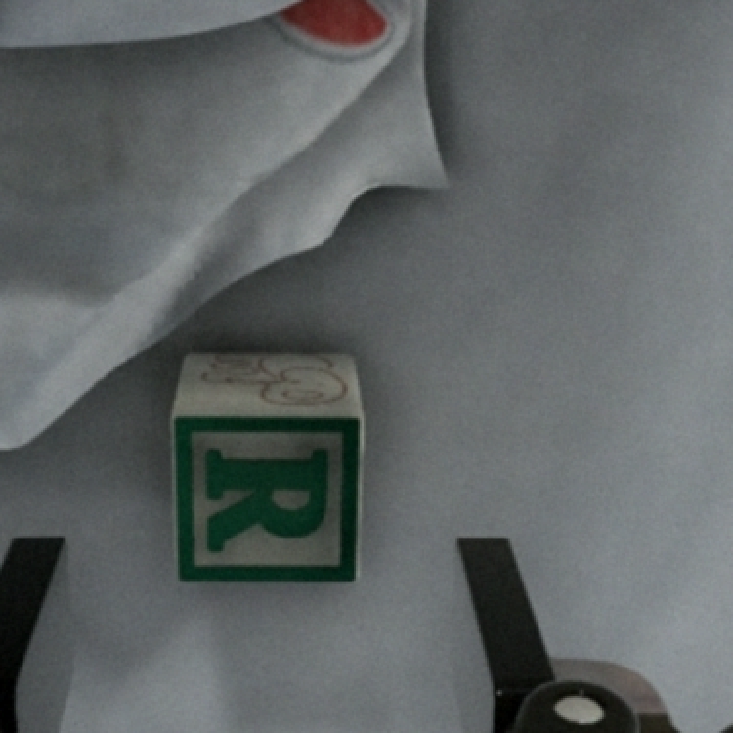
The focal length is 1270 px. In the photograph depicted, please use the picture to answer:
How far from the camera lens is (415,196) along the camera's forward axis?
0.714 feet

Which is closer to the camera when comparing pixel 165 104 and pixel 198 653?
pixel 165 104

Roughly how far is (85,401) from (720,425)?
116 mm

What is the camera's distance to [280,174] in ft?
0.636

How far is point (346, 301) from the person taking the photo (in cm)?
22.3

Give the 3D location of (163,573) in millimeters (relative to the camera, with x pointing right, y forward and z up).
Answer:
(-39, 239, -40)

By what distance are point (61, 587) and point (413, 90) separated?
9.6 cm

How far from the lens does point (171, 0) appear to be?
143mm

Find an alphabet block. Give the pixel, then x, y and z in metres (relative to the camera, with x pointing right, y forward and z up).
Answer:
(258, 520), at (-0.017, 0.202, -0.025)

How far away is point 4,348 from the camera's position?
174mm

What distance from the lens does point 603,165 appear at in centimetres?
21.8

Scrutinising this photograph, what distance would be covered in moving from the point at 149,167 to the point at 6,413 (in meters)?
0.042

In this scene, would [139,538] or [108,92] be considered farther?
[139,538]

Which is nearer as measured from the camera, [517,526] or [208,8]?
[208,8]

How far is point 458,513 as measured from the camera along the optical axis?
0.238 metres

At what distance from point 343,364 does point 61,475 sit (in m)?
0.057

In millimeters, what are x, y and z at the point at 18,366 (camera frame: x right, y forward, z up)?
(-49, 175, 0)

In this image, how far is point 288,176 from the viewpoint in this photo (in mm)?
195
